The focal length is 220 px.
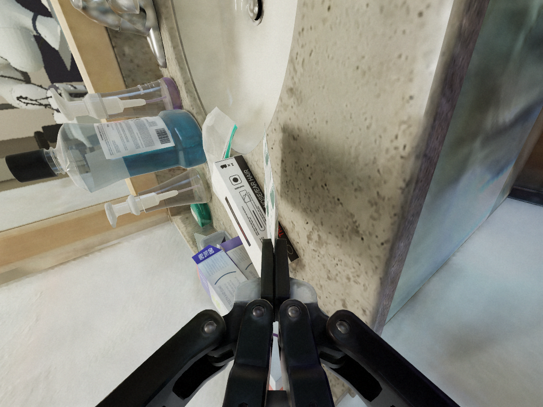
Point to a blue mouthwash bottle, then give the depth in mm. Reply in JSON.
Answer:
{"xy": [86, 149], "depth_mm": 324}

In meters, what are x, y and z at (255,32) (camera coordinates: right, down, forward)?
(-0.030, -0.319, 0.417)

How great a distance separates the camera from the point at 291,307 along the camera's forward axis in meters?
0.089

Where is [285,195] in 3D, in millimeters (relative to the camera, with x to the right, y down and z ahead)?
(15, -9, 254)

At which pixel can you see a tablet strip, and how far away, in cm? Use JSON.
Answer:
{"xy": [271, 187], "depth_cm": 12.2}

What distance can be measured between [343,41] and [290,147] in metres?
0.093

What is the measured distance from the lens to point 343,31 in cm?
13.8

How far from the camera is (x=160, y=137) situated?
1.227 feet

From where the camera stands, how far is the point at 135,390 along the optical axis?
6.9cm

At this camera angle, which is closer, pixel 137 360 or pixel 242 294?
pixel 242 294

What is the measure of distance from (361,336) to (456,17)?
13.8 centimetres

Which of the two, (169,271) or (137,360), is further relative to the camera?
(169,271)

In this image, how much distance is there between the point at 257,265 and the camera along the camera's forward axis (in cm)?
28.0

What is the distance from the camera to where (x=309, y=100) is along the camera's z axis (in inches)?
7.01

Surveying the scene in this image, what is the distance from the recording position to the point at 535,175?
0.669m

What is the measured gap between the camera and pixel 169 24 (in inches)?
15.21

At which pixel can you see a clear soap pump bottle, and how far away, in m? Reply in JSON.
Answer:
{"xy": [122, 106], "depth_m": 0.408}

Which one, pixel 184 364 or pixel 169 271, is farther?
pixel 169 271

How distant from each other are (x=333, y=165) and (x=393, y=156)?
4.9cm
